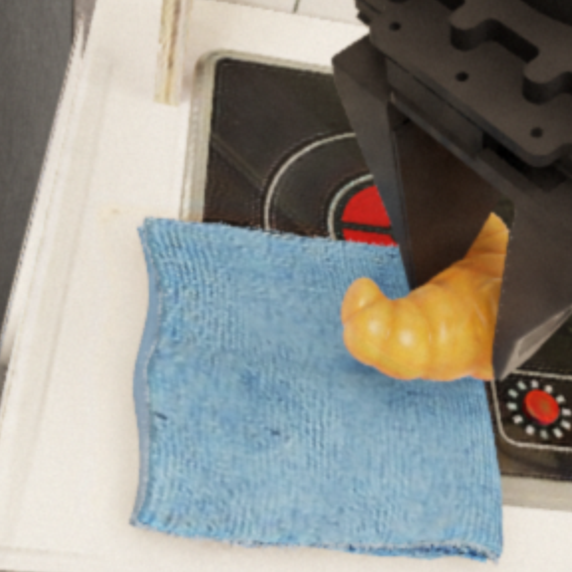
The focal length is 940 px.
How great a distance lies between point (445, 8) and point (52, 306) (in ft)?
0.546

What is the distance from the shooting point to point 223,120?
367 millimetres

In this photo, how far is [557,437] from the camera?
0.998 ft

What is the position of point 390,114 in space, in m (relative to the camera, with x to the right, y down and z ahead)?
(0.023, -0.038, 0.208)

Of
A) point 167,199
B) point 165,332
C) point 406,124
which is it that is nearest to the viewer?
point 406,124

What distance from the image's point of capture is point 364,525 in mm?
261

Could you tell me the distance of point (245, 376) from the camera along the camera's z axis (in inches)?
11.11

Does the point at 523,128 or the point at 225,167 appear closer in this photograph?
the point at 523,128

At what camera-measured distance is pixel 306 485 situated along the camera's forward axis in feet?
0.868

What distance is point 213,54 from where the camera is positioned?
39.0cm

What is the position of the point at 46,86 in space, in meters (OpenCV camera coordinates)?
(-0.243, -0.202, 0.965)

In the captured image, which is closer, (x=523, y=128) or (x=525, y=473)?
(x=523, y=128)

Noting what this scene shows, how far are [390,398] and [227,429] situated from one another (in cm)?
5.1

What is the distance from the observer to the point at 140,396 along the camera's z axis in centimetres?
28.0

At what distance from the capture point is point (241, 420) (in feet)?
0.897

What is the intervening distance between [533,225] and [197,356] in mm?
131

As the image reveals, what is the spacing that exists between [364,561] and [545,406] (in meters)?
0.084

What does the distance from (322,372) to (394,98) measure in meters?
0.109

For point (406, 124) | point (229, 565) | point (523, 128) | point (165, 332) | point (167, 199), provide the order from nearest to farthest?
point (523, 128)
point (406, 124)
point (229, 565)
point (165, 332)
point (167, 199)

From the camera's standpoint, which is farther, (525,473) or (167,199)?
(167,199)

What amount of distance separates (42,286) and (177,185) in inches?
2.64

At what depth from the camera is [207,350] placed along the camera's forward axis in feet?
0.939

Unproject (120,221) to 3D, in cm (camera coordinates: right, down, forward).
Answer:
(-5.8, -2.2, 33.0)
